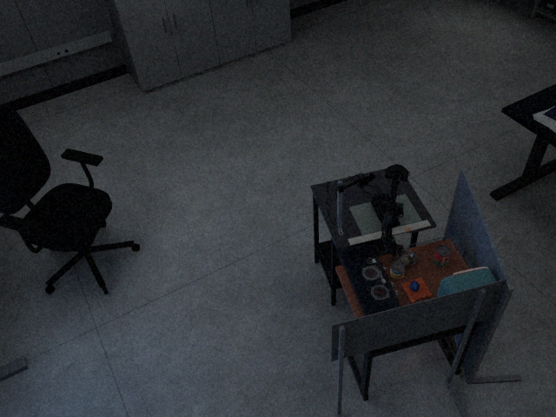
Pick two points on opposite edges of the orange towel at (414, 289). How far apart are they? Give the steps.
True size ~ 10.3 cm
Endpoints: (406, 293), (426, 285)
Size in the image = sqrt((426 - 406)**2 + (293 - 285)**2) = 22 px
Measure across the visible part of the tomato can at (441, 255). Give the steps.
True size ~ 9.8 cm
Endpoints: (439, 265), (444, 245)
Size in the image = sqrt((444 - 439)**2 + (265 - 245)**2) = 21 px
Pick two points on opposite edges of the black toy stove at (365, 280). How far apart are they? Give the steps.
True size ~ 17.1 cm
Endpoints: (352, 286), (385, 272)
Size in the image = sqrt((385 - 352)**2 + (286 - 272)**2) = 36 px
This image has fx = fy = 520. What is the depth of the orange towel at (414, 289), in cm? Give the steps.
Distance from the camera = focal length * true size / size in the image = 520 * 10.3 / 22 = 243.5 cm
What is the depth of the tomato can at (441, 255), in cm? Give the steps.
Distance from the camera = focal length * true size / size in the image = 520 * 9.8 / 21 = 242.7 cm
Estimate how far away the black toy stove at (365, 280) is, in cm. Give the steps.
Distance from the camera = focal length * true size / size in the image = 520 * 17.1 / 36 = 247.0 cm
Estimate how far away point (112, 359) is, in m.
3.01
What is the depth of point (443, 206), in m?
3.65
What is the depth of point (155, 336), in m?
3.10
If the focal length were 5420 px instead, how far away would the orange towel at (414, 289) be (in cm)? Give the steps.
Distance from the camera = focal length * true size / size in the image = 5420 * 10.3 / 22 = 2537.5 cm
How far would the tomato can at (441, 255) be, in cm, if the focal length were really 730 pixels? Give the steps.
Distance from the camera = focal length * true size / size in the image = 730 * 9.8 / 21 = 340.7 cm
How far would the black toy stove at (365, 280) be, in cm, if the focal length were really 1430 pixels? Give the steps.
Distance from the camera = focal length * true size / size in the image = 1430 * 17.1 / 36 = 679.3 cm
